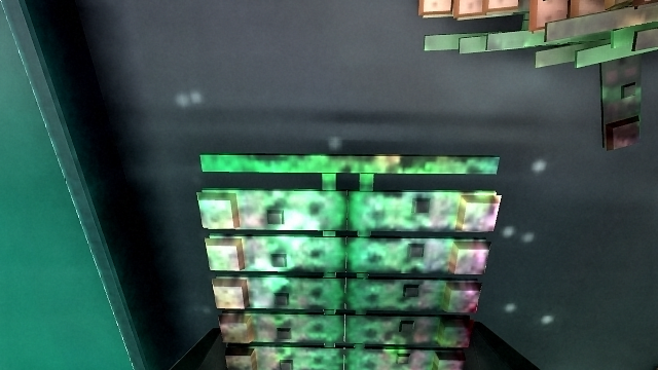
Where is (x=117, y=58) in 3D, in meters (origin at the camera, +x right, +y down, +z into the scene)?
(-0.059, -0.036, 0.110)

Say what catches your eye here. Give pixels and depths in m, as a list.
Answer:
- green circuit board panel (217,214): 0.086 m

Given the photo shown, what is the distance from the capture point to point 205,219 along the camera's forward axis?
0.285 feet

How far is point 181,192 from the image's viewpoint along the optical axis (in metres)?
0.13

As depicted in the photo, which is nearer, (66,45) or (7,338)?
(66,45)

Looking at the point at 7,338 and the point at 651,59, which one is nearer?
the point at 651,59

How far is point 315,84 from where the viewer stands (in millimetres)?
112

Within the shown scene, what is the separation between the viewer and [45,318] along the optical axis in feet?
0.52

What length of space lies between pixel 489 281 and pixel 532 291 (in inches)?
0.65

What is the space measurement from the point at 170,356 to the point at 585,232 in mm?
159

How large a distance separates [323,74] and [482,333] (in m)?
0.08

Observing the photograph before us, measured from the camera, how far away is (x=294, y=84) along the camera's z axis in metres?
0.11

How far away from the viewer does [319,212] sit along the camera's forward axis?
87 mm

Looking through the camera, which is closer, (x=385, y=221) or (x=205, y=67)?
(x=385, y=221)

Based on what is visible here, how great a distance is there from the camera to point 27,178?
132mm

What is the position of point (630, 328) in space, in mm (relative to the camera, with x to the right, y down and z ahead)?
(114, 54, 149)

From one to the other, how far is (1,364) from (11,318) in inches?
1.22

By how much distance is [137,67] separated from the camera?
0.365ft
